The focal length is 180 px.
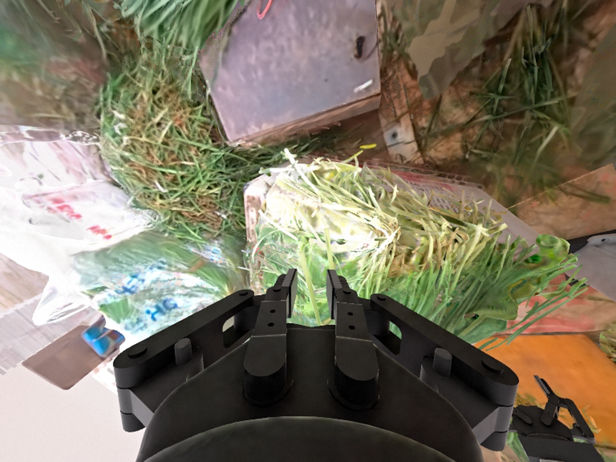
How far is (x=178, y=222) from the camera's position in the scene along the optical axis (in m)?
0.71

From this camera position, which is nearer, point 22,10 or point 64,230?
point 22,10

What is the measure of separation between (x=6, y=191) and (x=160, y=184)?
24.54 inches

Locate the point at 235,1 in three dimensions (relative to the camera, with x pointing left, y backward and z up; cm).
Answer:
(12.9, -32.7, 41.0)

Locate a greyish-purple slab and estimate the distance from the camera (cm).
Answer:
[275, 70], 36.5 cm

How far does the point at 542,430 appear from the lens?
0.36 m

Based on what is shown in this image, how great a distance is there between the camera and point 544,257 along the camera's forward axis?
0.28m

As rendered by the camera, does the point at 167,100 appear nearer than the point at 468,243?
No

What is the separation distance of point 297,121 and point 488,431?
0.47 m

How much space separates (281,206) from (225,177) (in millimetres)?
442

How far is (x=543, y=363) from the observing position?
0.66 meters

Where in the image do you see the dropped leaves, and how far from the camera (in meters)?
(545, 44), 0.392 meters

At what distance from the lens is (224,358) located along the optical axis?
0.209ft

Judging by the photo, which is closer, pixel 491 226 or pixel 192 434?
pixel 192 434

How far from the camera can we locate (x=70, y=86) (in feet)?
1.98

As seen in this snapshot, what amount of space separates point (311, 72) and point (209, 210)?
0.59m

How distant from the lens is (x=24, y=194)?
826 millimetres

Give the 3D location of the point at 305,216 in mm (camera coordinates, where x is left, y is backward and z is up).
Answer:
(3, -261, 21)

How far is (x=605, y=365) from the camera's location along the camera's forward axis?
1.936 feet
